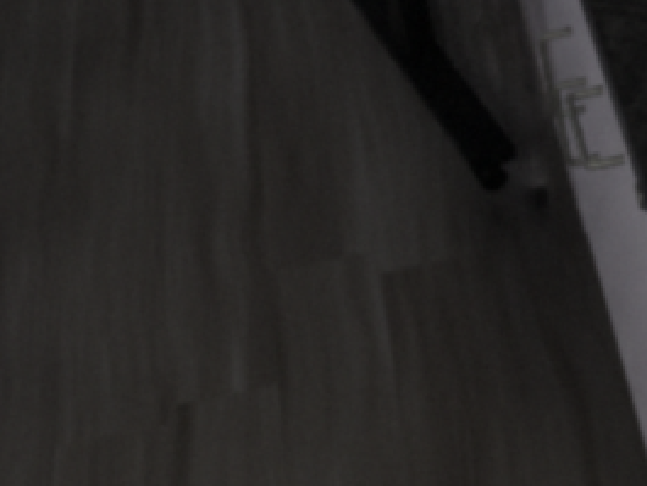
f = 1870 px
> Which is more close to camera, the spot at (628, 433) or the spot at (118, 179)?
The spot at (628, 433).
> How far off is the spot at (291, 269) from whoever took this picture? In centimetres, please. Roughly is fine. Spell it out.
Two hundred sixty-one centimetres.
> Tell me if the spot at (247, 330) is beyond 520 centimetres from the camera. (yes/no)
No.
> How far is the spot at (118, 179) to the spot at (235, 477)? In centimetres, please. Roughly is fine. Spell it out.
Sixty-seven centimetres.
